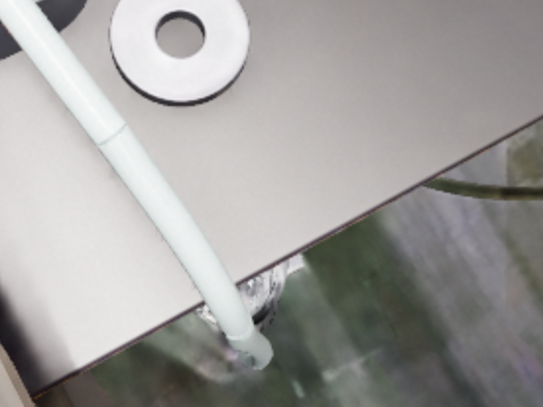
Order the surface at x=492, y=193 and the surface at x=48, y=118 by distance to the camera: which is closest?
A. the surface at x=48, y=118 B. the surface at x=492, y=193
A. the surface at x=48, y=118

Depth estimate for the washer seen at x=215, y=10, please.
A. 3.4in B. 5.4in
B. 5.4in

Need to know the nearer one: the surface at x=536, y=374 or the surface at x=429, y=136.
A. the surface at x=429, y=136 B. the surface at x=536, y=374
A. the surface at x=429, y=136

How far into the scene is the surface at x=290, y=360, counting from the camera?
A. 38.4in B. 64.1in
A. 38.4in

